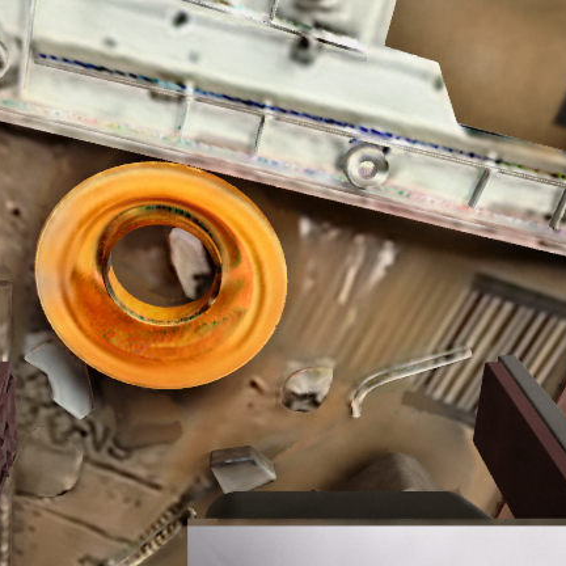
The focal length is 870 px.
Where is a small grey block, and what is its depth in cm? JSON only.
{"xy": [228, 463], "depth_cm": 26.2}
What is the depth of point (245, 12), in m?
0.211
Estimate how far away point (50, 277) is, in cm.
23.3
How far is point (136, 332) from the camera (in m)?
0.247
